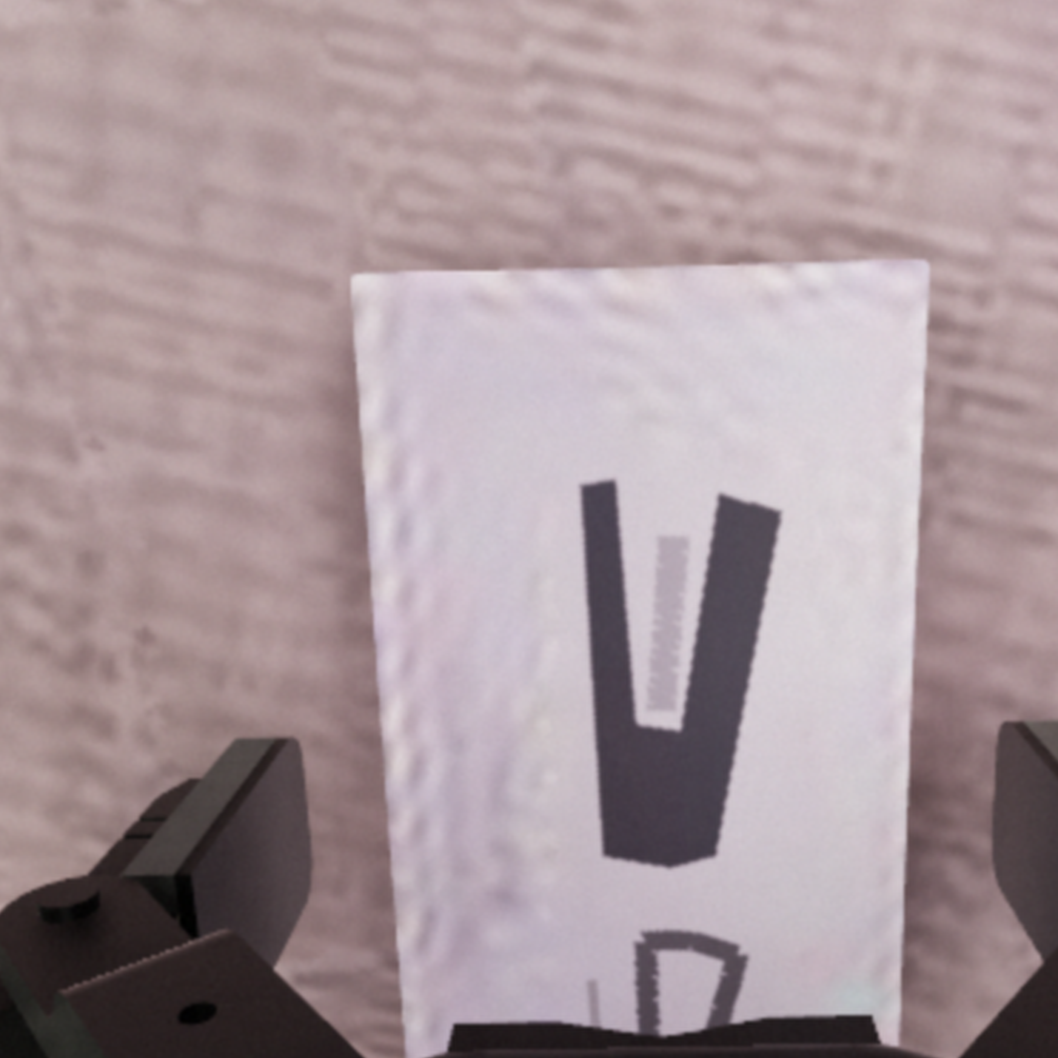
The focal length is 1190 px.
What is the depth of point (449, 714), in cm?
13.9
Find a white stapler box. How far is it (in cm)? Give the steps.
Location: (628, 648)
Opposite edges: (376, 666), (912, 653)
Apparent size = √((912 − 376)² + (666 − 653)²) = 536 px
True size ≈ 6.2 cm
Distance = focal length × true size ÷ apparent size = 1190 × 6.2 ÷ 536 = 13.8 cm
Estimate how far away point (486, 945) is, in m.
0.146
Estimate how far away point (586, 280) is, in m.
0.127
